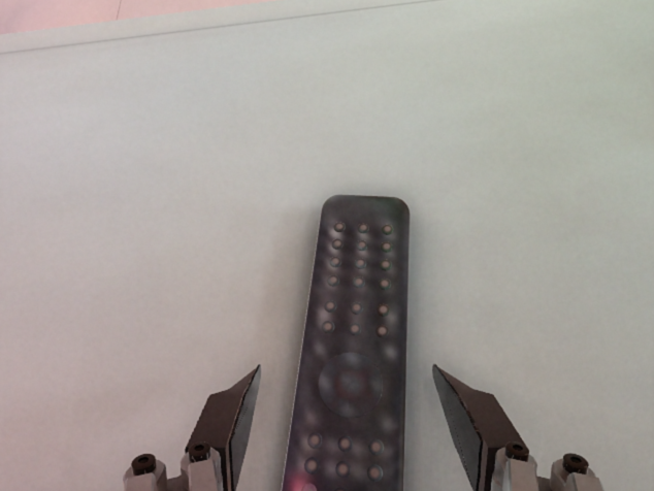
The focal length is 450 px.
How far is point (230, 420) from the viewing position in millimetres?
135

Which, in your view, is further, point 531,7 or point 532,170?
point 531,7

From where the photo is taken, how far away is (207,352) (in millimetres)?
220

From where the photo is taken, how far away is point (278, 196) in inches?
10.43

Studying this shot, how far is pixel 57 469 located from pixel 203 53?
11.05 inches

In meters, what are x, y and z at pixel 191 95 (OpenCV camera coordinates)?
(-0.094, -0.104, 0.316)

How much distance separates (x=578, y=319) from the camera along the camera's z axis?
0.215 metres

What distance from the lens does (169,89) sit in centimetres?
32.1

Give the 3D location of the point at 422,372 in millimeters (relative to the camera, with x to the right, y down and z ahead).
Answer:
(44, 58, 207)

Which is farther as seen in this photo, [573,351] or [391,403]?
[573,351]

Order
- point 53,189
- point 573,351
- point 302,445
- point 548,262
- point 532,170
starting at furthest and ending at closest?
point 53,189
point 532,170
point 548,262
point 573,351
point 302,445

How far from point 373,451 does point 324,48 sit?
0.272 metres

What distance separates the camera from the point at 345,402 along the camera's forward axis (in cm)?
18.5

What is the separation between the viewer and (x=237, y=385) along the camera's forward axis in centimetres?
15.7

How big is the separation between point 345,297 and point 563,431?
0.353ft

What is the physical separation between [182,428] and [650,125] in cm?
30.8

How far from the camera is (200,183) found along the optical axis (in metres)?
0.275
